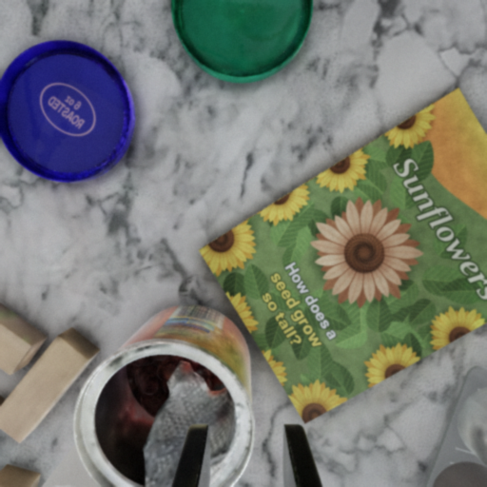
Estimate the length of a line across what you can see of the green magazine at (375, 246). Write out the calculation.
Actual span ≈ 12.9 cm
Opposite edges: (328, 168), (438, 349)
Apparent span = √((438 − 328)² + (349 − 168)²) = 212 px
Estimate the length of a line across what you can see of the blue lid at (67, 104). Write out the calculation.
Actual span ≈ 8.8 cm
Opposite edges: (67, 39), (67, 182)
Apparent span = 182 − 39 = 143 px
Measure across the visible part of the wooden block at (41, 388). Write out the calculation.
Actual span ≈ 7.8 cm
Opposite edges: (5, 432), (84, 336)
Apparent span = √((84 − 5)² + (432 − 336)²) = 124 px
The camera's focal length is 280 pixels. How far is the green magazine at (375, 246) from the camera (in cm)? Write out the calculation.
Distance = focal length × actual span / apparent span = 280 × 12.9 / 212 = 17.0 cm
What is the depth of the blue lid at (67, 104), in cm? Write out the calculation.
Distance = focal length × actual span / apparent span = 280 × 8.8 / 143 = 17.2 cm
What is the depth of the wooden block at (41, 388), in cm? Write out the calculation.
Distance = focal length × actual span / apparent span = 280 × 7.8 / 124 = 17.6 cm
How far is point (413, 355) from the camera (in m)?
0.169
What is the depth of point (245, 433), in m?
0.132
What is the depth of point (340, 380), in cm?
17.3
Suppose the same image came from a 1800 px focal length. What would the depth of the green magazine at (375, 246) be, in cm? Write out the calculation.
Distance = focal length × actual span / apparent span = 1800 × 12.9 / 212 = 109.5 cm
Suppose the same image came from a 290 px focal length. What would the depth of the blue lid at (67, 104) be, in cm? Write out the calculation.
Distance = focal length × actual span / apparent span = 290 × 8.8 / 143 = 17.8 cm
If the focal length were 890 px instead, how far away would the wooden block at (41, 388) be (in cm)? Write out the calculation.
Distance = focal length × actual span / apparent span = 890 × 7.8 / 124 = 56.0 cm
